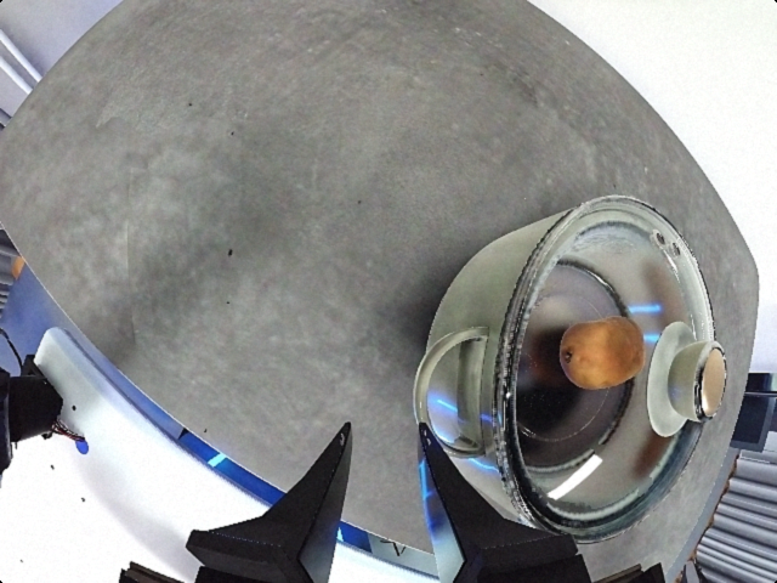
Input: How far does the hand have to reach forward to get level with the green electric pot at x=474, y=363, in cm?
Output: approx. 4.0 centimetres
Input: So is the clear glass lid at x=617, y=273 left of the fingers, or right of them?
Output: right
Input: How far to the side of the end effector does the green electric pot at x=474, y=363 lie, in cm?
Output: 4.7 centimetres to the right
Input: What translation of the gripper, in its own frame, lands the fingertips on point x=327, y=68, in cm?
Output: 6.4 centimetres to the left, then 21.4 centimetres up, then 26.7 centimetres forward
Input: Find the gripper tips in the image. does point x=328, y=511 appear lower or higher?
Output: lower
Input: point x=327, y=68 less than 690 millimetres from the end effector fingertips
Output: yes
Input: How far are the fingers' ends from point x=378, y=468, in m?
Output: approx. 0.156 metres
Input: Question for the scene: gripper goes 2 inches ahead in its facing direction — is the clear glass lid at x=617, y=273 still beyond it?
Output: no
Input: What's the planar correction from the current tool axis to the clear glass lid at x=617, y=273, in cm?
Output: 12.5 centimetres to the right, then 6.0 centimetres up
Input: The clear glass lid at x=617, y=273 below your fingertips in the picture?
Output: no
